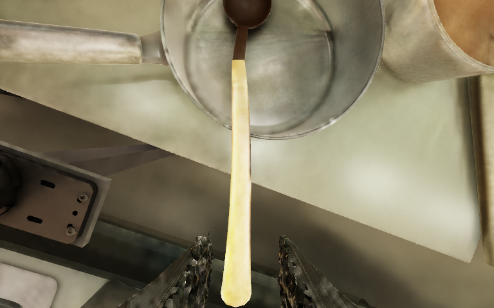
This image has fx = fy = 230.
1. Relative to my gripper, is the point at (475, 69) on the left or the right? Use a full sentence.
Measured against the claw, the point at (475, 69) lies right.
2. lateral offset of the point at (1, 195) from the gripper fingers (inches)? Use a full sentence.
The left/right gap between the gripper fingers and the point at (1, 195) measures 9.3 in left.
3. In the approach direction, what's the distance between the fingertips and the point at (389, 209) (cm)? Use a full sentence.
Ignoring sideways offset, the point at (389, 209) is ahead of the fingertips along the gripper's pointing direction by 18.3 cm.
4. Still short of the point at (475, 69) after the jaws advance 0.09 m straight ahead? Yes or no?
Yes
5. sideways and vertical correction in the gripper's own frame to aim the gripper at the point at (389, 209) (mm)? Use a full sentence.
To line the gripper up with the point at (389, 209) in its own frame, it should move 183 mm right and 106 mm down.
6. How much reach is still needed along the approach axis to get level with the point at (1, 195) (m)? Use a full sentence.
Looking down the gripper's axis, the fingertips are behind the point at (1, 195) by 0.112 m.
